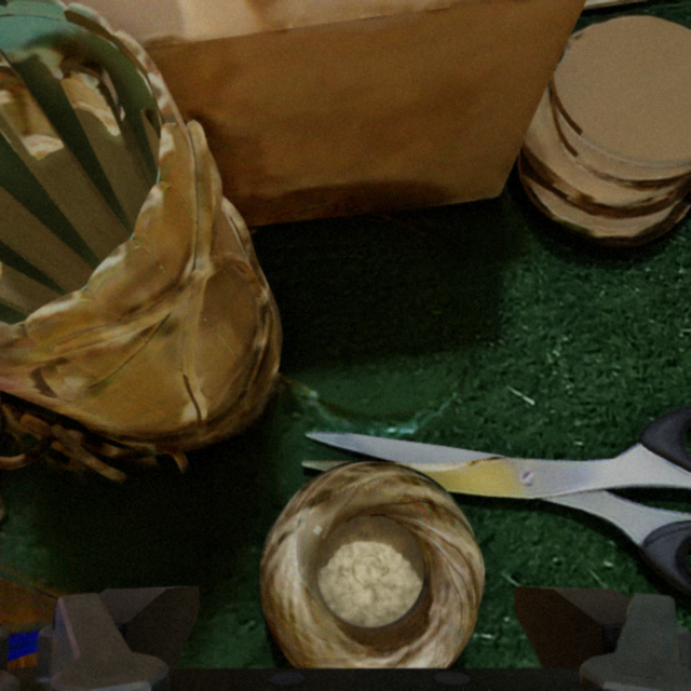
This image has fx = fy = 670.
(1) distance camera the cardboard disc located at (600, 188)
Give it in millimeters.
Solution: 224 mm
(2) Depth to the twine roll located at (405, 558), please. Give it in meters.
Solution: 0.206 m
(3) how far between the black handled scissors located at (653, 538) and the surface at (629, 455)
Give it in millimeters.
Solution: 26 mm
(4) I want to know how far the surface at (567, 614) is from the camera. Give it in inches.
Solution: 5.0 in
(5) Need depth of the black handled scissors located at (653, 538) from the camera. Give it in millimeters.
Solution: 209 mm
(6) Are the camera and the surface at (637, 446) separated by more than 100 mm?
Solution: Yes
